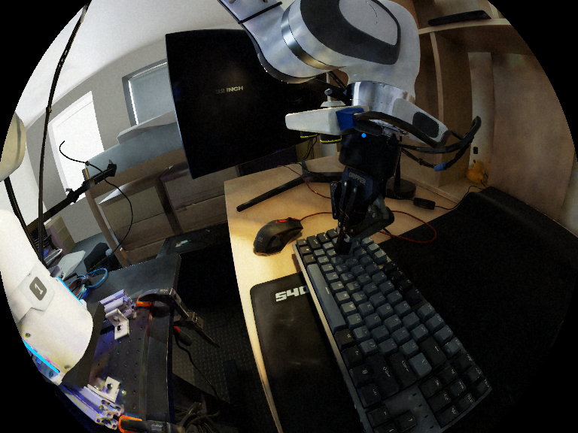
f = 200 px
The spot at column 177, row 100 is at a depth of 40.1 cm.
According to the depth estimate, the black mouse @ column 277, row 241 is 38.3 cm from the camera.
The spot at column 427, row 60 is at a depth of 48.3 cm.
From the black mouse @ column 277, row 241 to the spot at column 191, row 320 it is 24.3 cm.
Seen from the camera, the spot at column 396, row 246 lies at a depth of 33.4 cm.
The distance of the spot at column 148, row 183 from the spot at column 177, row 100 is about 133.5 cm.
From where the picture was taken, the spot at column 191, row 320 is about 34.0 cm away.
